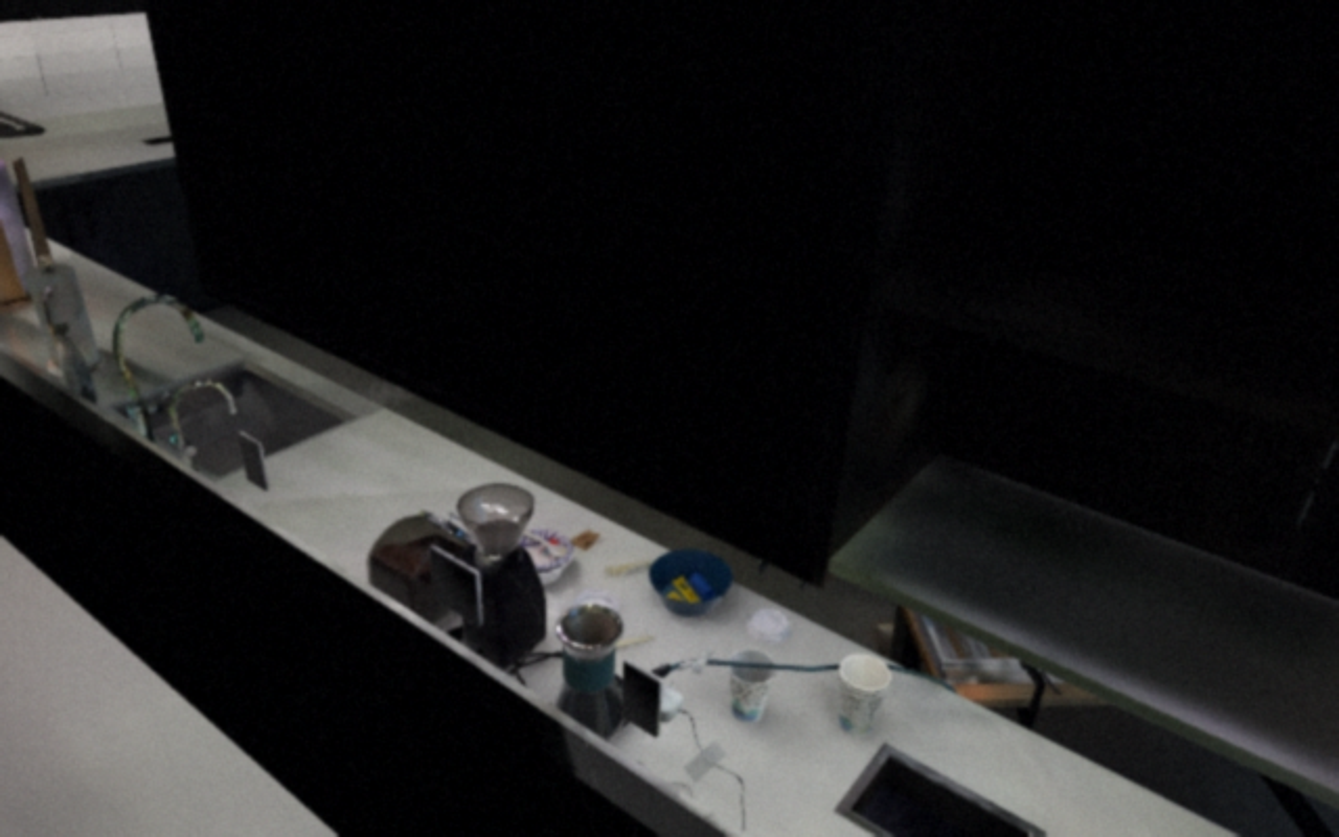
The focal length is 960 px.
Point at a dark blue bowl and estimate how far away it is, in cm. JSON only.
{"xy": [701, 559], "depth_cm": 208.0}
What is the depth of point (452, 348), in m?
1.403
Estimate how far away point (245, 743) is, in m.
2.661
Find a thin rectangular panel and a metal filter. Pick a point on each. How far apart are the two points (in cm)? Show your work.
Thin rectangular panel: at (448, 591), depth ≈ 165.9 cm
Metal filter: at (607, 626), depth ≈ 163.1 cm
Difference across the image ≈ 28.3 cm
Depth difference = 165.9 - 163.1 = 2.8 cm
Distance = sqrt(difference across the image^2 + depth difference^2) = sqrt(28.3^2 + 2.8^2) = 28.4 cm
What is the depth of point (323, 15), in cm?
130.4
